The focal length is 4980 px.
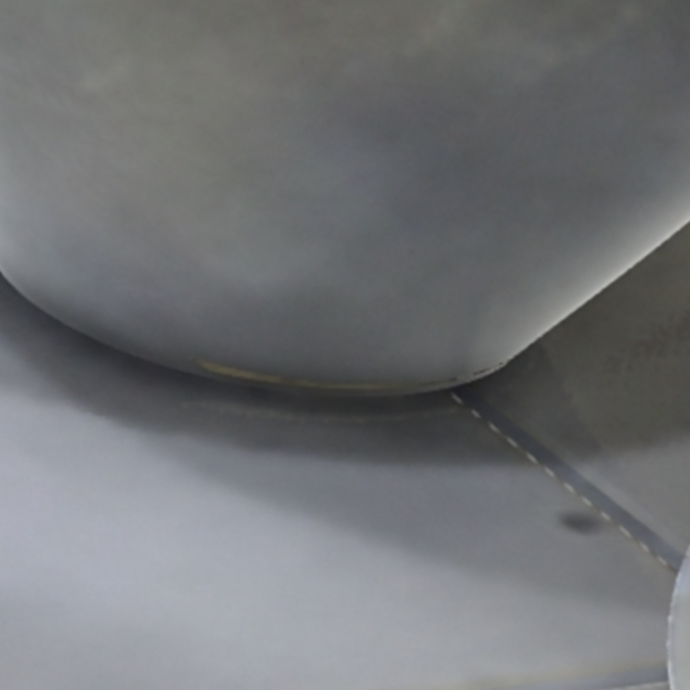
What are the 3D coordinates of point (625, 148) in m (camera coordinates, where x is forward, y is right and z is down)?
(0.474, 0.027, -0.019)

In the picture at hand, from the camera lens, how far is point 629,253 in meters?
0.499

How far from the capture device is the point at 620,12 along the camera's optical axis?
0.459m

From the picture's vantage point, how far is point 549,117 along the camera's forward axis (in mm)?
465

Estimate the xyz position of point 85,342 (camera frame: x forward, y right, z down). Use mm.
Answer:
(506, -26, 0)

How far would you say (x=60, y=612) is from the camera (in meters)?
0.449

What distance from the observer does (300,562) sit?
0.468 metres

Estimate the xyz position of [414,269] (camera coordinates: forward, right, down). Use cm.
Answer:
(48.3, 0.7, -0.7)

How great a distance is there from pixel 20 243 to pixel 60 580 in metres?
0.055

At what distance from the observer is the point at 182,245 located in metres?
0.482

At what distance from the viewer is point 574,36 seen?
45.9 centimetres

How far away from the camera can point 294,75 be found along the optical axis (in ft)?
1.505

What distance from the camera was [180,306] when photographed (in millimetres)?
492

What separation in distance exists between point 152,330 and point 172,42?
47 millimetres
